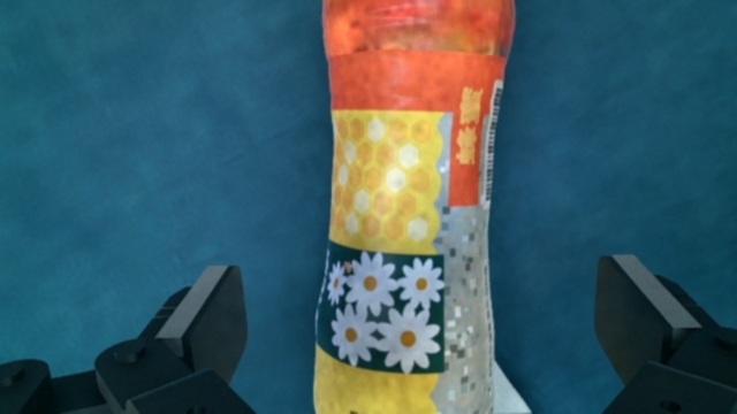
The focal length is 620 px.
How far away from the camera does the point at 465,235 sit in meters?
0.206

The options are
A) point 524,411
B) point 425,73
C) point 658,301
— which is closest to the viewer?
point 658,301

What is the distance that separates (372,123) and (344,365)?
3.21 inches

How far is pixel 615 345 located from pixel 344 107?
0.375ft

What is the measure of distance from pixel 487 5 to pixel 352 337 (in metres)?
0.115

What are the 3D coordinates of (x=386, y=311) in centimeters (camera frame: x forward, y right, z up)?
(20.3, 0.6, -3.4)

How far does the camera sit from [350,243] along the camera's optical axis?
0.209m

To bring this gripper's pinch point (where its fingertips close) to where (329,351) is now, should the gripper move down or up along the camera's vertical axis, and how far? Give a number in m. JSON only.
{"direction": "down", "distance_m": 0.030}

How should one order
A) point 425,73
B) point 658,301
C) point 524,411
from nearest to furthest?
point 658,301 < point 425,73 < point 524,411

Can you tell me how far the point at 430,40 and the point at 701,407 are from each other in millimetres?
137

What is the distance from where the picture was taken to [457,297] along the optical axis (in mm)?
206

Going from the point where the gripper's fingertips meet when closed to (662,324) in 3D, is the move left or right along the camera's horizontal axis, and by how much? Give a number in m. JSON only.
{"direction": "right", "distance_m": 0.040}

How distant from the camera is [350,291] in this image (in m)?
0.207

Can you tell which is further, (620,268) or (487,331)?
(487,331)

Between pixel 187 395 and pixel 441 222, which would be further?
pixel 441 222

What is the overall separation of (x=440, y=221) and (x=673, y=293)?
83 millimetres

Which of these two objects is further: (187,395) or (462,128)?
(462,128)

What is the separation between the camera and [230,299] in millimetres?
141

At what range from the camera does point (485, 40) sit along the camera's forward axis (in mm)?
196

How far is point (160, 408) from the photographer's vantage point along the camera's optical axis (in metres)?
0.084

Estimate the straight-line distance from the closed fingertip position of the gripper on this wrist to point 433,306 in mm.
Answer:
49

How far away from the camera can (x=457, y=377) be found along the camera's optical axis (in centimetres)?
20.6

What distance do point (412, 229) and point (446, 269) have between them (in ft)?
0.058

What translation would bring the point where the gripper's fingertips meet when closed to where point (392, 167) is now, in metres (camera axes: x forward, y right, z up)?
(0.044, -0.004, 0.033)

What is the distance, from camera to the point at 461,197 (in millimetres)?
203

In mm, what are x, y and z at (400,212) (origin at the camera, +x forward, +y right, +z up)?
(200, 10, -2)

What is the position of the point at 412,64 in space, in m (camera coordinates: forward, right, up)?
(0.192, 0.014, 0.044)
